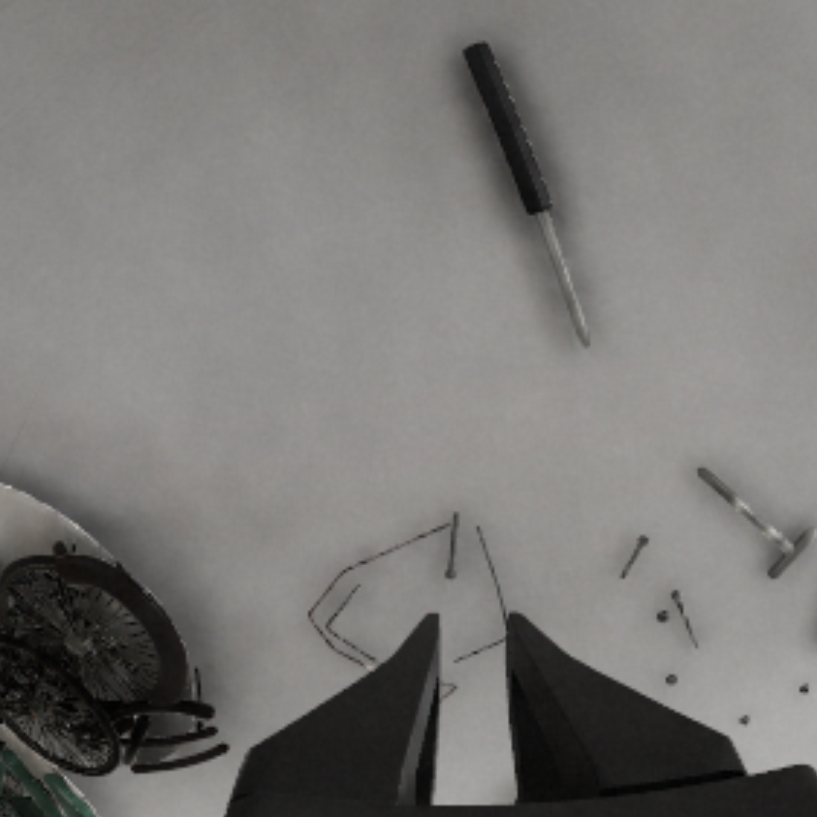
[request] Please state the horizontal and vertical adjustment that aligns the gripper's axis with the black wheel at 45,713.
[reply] Translate 0.148 m left and 0.059 m down.
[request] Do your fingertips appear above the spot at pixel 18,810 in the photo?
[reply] Yes.
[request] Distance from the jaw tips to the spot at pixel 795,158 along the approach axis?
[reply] 0.033 m more.
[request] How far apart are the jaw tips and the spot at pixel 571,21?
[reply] The gap is 0.150 m.
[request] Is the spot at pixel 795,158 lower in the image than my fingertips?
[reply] No.
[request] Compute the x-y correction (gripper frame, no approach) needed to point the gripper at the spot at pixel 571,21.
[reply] Go 0.024 m right and 0.144 m up.
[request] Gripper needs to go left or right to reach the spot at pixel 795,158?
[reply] The answer is right.
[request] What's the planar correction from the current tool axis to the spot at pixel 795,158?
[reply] Go 0.087 m right and 0.116 m up.
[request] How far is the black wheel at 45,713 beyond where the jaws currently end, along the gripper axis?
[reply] That'd be 0.008 m.
